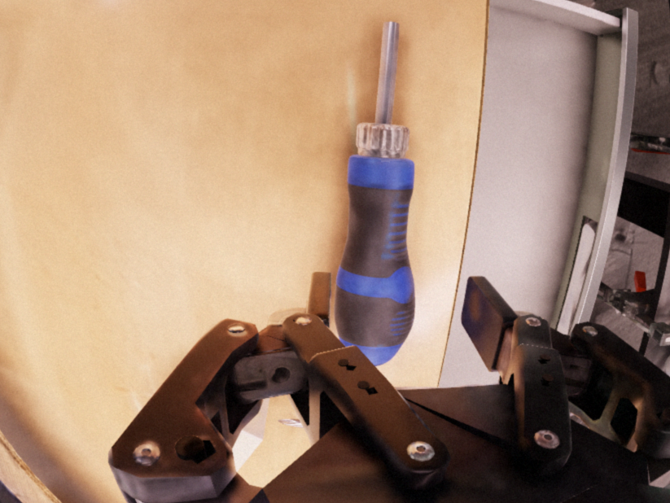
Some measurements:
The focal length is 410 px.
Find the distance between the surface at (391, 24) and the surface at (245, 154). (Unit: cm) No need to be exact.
10 centimetres
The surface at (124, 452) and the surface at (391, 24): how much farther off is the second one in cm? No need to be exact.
11 centimetres
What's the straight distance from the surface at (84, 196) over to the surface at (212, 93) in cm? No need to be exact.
10 centimetres
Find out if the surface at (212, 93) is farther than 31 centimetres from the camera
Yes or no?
no
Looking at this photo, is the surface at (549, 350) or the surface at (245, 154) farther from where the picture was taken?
the surface at (245, 154)
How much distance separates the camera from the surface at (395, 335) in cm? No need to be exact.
21 centimetres
